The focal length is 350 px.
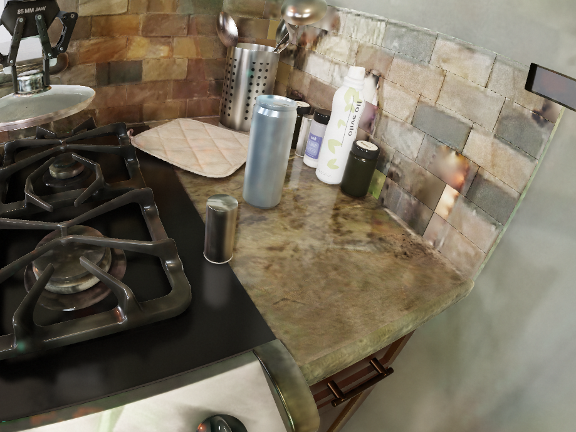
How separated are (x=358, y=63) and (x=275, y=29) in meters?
0.29

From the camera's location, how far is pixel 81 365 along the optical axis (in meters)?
0.25

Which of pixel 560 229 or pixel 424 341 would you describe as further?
pixel 424 341

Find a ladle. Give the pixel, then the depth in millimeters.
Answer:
(301, 14), 538 millimeters

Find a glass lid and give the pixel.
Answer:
(18, 115)

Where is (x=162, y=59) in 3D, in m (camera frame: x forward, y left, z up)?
(0.649, 0.260, 0.326)

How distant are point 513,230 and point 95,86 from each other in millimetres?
766

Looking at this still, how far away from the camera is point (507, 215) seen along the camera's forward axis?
389mm

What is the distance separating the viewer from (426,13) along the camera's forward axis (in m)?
0.44

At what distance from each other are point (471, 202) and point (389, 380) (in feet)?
1.35

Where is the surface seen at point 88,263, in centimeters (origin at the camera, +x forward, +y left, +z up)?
(28.0, 18.1, -4.1)

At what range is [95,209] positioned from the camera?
0.34 m

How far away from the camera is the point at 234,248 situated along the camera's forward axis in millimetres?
420

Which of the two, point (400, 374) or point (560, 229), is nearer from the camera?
point (560, 229)

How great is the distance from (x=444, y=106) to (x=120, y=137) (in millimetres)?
519

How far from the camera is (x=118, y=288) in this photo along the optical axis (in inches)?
10.64

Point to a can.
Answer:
[274,146]

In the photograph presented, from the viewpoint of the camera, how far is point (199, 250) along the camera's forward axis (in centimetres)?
40.2

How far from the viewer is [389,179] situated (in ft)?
1.83
